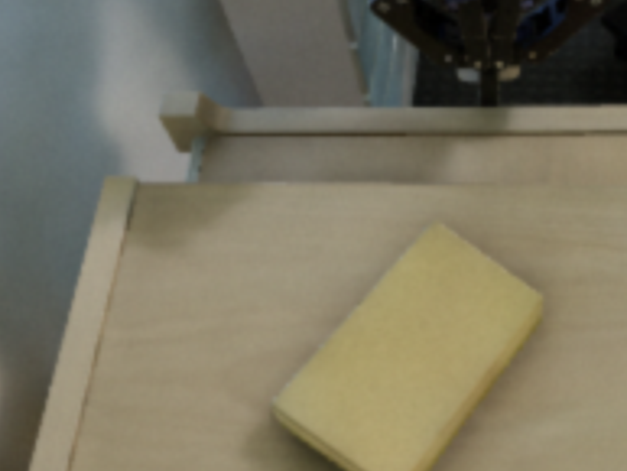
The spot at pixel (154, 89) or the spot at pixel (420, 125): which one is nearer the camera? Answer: The nearer to the camera, of the spot at pixel (154, 89) and the spot at pixel (420, 125), is the spot at pixel (420, 125).
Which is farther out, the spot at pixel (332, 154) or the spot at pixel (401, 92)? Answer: Of the spot at pixel (332, 154) and the spot at pixel (401, 92), the one with the larger depth is the spot at pixel (401, 92).
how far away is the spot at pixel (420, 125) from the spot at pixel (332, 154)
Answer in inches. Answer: The Euclidean distance from the spot at pixel (332, 154) to the spot at pixel (420, 125) measures 2.1 in.
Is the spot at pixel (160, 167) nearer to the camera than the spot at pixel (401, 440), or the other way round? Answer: Of the spot at pixel (160, 167) and the spot at pixel (401, 440), the one nearer the lens is the spot at pixel (401, 440).
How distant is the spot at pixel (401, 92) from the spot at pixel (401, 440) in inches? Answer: The distance of the spot at pixel (401, 440) from the spot at pixel (401, 92) is about 32.1 in.
